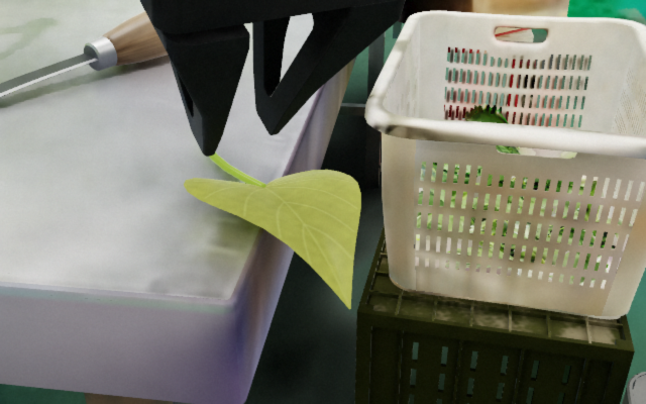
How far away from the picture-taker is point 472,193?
91.4cm

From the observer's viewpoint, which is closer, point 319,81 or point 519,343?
point 319,81

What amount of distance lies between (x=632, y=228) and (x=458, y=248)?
28.9cm

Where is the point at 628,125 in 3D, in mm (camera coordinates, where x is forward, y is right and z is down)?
(1183, 527, -132)

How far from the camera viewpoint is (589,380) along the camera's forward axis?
96.8 centimetres

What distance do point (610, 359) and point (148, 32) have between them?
0.810m

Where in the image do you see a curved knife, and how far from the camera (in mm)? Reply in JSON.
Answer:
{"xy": [117, 47], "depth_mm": 352}

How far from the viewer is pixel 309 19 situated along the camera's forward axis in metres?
0.451

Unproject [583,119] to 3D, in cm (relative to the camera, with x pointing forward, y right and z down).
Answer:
(137.2, 52.3, -16.5)

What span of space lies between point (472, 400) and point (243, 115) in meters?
0.847

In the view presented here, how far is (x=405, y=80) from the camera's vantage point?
3.812 ft

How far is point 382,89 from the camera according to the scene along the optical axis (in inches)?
38.38

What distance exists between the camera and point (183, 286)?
0.195 metres

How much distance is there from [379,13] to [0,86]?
0.706 ft

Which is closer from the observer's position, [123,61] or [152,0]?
[152,0]

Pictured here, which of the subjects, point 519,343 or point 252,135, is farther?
point 519,343

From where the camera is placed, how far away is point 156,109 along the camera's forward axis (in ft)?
1.027

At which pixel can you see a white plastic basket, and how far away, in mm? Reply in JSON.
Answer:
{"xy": [620, 146], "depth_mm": 804}

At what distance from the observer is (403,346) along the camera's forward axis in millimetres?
1018
